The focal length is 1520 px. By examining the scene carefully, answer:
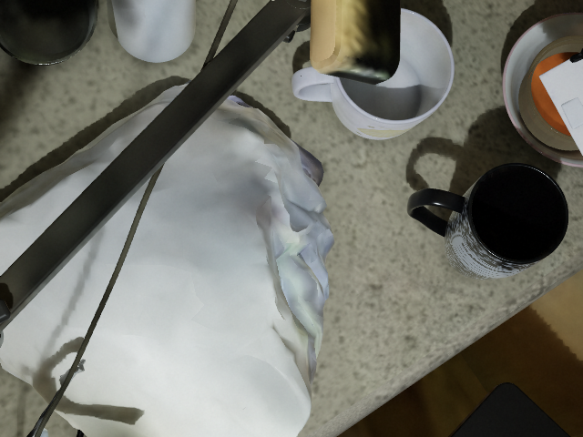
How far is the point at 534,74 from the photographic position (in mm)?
1426

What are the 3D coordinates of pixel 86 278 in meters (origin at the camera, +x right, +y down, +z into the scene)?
(-0.165, 0.048, 1.225)

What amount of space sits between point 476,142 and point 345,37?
712mm

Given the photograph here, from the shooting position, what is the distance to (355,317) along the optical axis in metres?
1.40

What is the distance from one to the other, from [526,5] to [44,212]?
0.52 meters

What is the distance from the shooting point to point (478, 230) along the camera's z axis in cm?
141.6

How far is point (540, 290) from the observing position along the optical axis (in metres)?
1.42

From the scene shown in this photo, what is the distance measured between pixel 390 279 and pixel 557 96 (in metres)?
0.28

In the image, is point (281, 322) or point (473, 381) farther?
point (473, 381)

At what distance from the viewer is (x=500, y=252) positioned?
1.41m

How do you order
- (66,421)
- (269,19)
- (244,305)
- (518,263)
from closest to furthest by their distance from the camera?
(269,19)
(244,305)
(518,263)
(66,421)

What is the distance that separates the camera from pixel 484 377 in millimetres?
2119

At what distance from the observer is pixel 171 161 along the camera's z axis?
1.28 metres

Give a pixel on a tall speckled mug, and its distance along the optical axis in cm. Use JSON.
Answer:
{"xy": [496, 228], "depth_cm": 141.6}

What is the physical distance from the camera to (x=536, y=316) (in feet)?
5.80

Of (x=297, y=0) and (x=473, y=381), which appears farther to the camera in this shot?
(x=473, y=381)

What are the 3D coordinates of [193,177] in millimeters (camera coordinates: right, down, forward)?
(-81, -34, 1260)

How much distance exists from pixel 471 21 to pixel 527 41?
0.08 m
